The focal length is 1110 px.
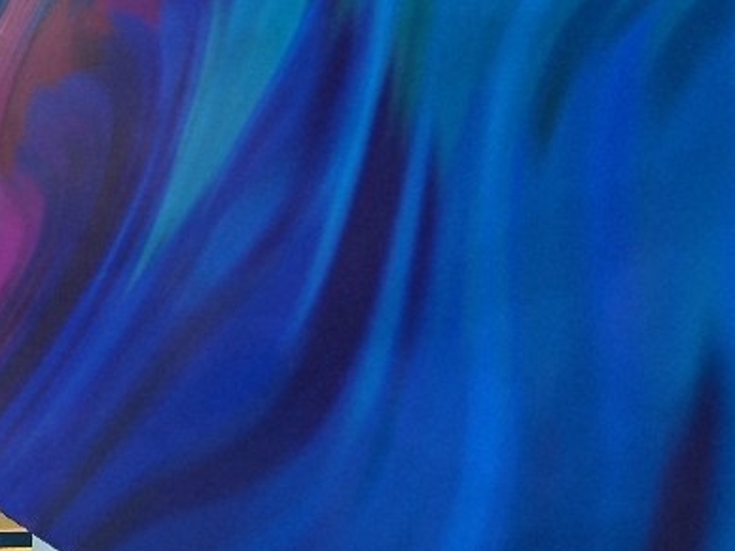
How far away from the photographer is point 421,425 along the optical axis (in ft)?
0.298

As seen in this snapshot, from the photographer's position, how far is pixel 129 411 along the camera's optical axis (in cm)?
12.6

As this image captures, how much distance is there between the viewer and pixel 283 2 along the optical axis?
0.142m

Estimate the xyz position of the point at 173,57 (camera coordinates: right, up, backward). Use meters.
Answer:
(-0.028, 0.032, -0.160)

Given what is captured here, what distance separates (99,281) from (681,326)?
89 mm

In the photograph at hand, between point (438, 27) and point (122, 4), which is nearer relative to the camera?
point (438, 27)

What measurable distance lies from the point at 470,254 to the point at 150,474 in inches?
1.75

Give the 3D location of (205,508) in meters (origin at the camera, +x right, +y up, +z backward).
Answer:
(-0.016, -0.023, -0.107)

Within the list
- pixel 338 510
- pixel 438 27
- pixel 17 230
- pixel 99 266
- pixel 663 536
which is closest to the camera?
pixel 663 536

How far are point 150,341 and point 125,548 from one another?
0.025 metres

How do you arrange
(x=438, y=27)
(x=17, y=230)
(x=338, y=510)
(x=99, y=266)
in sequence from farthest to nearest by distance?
(x=17, y=230)
(x=99, y=266)
(x=438, y=27)
(x=338, y=510)

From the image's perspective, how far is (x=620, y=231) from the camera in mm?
85

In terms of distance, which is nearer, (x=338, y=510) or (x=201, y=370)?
(x=338, y=510)

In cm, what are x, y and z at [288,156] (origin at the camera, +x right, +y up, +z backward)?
(-0.9, 1.3, -12.5)

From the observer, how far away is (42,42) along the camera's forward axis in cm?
20.9

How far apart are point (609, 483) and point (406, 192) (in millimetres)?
40

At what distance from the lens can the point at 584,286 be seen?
8.5 centimetres

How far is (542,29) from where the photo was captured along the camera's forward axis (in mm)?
102

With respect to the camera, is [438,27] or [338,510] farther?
[438,27]

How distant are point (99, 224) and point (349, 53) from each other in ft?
0.161

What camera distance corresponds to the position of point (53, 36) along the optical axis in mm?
205

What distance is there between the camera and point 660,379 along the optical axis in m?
0.076
